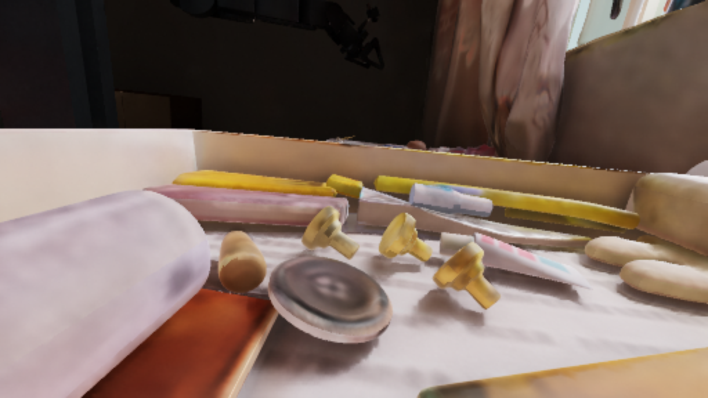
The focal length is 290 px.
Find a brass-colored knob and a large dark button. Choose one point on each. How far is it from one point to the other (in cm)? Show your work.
Brass-colored knob: at (461, 278), depth ≈ 8.3 cm
Large dark button: at (313, 292), depth ≈ 7.1 cm
Difference in the image plane ≈ 4.1 cm
Depth difference = 8.3 - 7.1 = 1.2 cm
Straight-line distance = sqrt(difference in the image plane^2 + depth difference^2) = sqrt(4.1^2 + 1.2^2) = 4.3 cm
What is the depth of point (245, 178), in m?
0.15
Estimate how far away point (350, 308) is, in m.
0.07
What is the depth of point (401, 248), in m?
0.10
